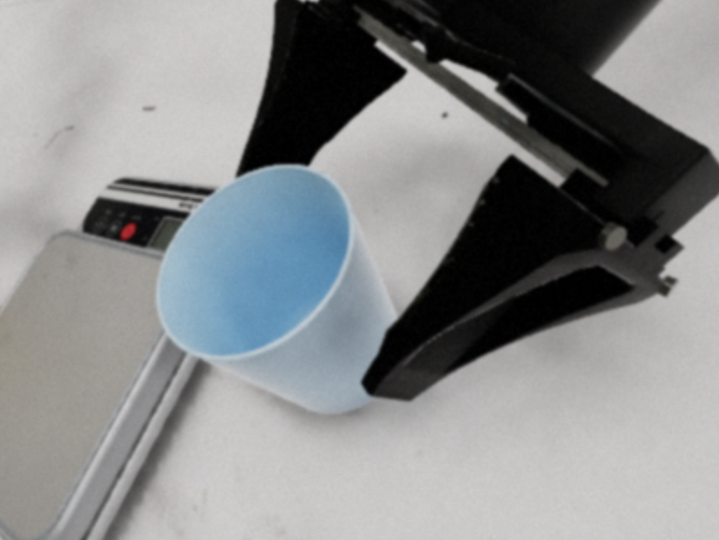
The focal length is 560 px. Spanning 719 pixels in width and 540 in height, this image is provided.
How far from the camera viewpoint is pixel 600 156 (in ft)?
0.47

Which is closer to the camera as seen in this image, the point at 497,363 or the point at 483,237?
the point at 483,237

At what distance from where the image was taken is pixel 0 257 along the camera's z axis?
0.39 m

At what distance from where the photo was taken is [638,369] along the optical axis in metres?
0.20

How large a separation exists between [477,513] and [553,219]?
4.75 inches

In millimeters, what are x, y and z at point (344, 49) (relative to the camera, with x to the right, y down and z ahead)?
(-8, -80, 210)

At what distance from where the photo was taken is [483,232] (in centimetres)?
13.3

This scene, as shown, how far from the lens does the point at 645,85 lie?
0.26 meters

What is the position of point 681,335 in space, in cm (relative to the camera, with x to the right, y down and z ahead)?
(10.2, 2.2, 20.7)

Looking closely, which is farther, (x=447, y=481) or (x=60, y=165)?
(x=60, y=165)

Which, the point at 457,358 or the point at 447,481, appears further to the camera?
the point at 447,481

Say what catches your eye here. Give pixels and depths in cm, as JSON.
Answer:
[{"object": "silver electronic scale", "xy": [94, 324], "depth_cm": 25.8}, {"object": "light blue cup", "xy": [317, 316], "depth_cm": 16.0}]

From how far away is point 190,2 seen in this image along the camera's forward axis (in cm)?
47.6

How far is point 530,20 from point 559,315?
0.236 ft

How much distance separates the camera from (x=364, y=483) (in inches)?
8.39

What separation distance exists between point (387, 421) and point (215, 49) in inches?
12.73

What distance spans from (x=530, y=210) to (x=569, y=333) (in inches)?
4.32

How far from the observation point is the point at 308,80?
0.21 m
